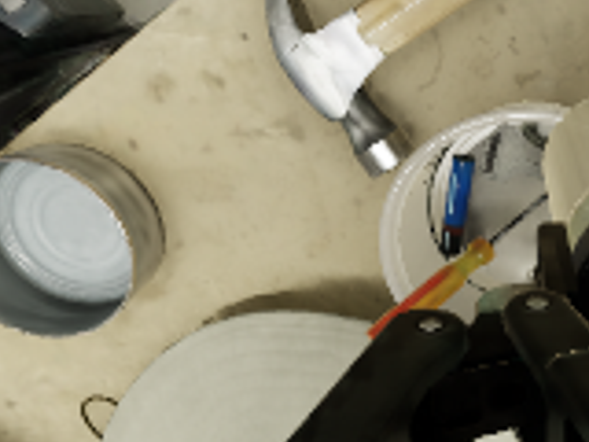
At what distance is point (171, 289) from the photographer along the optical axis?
38.3 centimetres

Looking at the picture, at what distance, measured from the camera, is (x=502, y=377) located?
111 mm

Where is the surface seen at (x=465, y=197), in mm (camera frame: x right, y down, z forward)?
(79, -11, 306)

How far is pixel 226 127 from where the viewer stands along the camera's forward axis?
1.122ft

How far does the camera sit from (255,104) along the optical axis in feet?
1.096

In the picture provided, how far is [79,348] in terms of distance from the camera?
411 mm

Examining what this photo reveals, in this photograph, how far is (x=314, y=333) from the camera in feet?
1.068

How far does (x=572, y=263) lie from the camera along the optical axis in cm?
12.9

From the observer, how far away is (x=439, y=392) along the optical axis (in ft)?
0.365
